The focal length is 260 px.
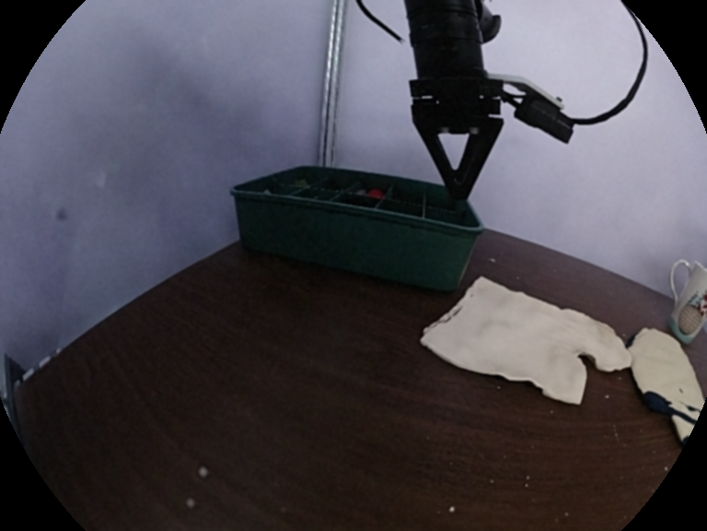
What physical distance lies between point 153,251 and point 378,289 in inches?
12.41

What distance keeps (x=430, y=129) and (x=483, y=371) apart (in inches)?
7.35

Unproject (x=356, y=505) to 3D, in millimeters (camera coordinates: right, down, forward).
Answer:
(2, 127, 96)

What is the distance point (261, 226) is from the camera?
0.296 meters

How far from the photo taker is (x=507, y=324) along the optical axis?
0.232m

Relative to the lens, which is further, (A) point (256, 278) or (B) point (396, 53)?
(B) point (396, 53)

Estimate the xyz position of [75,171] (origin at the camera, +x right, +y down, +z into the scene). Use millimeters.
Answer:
(-309, -104, 154)

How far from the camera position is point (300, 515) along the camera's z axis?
0.088 meters

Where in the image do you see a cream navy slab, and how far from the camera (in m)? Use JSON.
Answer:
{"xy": [633, 344], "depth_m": 0.185}

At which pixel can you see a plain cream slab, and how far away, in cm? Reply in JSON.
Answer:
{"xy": [522, 339], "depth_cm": 21.3}

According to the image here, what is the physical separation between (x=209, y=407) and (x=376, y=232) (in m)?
0.213

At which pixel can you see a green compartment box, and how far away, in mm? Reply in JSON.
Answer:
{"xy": [388, 236], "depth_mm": 258}

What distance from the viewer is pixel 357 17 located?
0.429 m

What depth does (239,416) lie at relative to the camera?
13.7 centimetres

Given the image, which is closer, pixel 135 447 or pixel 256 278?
pixel 135 447

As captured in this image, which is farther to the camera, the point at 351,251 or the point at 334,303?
the point at 351,251

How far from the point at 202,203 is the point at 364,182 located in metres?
0.284

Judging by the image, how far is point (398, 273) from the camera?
27.7cm

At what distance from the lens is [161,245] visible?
0.304 meters

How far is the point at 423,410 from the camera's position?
154 millimetres
